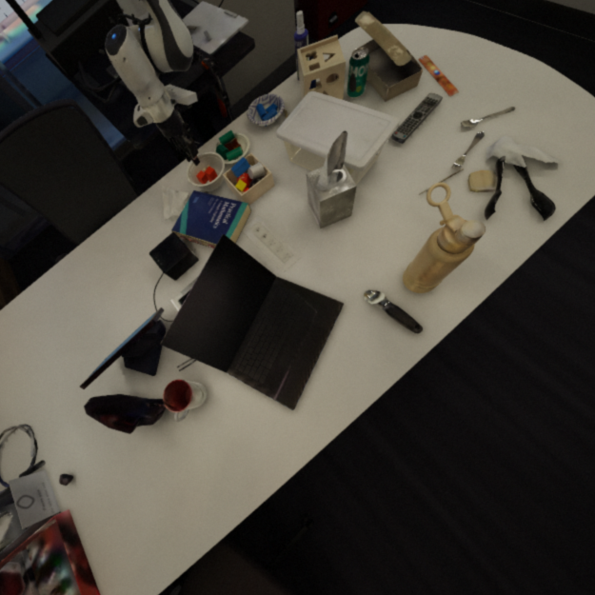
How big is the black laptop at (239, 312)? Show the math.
Actual size ≈ 40.4 cm
Edge pixels: (191, 289), (320, 353)
Apparent size = √((320 - 191)² + (353 - 289)²) = 144 px
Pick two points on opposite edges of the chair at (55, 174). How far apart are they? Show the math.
Actual size ≈ 43.5 cm
Edge pixels: (23, 201), (103, 137)
Apparent size = √((103 - 23)² + (201 - 137)²) = 102 px
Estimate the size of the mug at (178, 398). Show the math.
Actual size ≈ 10.9 cm
Edge pixels: (167, 408), (198, 382)
Apparent size = √((198 - 167)² + (408 - 382)²) = 40 px
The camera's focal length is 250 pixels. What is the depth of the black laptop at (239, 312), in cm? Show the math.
Distance = focal length · actual size / apparent size = 250 · 40.4 / 144 = 70.1 cm
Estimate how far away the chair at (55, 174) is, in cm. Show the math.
Distance = focal length · actual size / apparent size = 250 · 43.5 / 102 = 106.6 cm
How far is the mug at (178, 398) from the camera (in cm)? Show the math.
Distance = focal length · actual size / apparent size = 250 · 10.9 / 40 = 68.1 cm
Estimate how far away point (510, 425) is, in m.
1.189
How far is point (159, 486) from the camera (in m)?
0.737
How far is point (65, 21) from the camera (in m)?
1.082
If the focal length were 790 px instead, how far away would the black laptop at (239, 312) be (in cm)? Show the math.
Distance = focal length · actual size / apparent size = 790 · 40.4 / 144 = 221.6 cm
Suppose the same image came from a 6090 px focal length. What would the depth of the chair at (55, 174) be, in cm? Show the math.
Distance = focal length · actual size / apparent size = 6090 · 43.5 / 102 = 2597.2 cm
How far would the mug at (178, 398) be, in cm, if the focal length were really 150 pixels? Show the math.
Distance = focal length · actual size / apparent size = 150 · 10.9 / 40 = 40.9 cm
